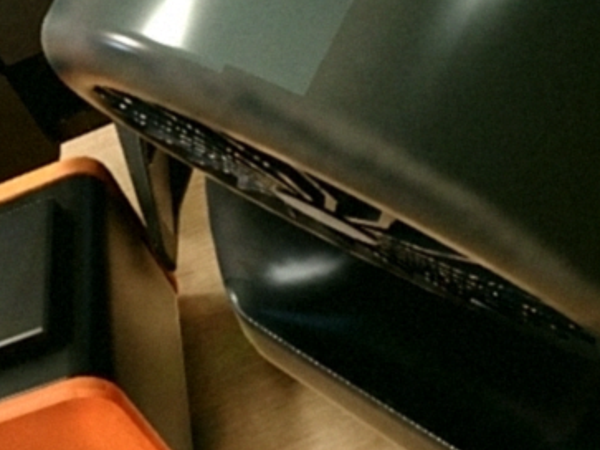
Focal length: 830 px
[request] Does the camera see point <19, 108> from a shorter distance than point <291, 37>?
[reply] no
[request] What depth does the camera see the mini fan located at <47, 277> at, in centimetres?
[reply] 21.5 cm
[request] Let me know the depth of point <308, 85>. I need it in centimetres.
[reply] 11.3 cm
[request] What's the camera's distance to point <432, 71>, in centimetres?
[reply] 11.2 cm
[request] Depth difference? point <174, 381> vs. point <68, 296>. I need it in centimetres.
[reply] 3.9 cm
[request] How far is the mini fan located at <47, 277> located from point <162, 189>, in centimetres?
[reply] 7.6 cm
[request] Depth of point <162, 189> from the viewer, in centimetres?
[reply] 28.3 cm
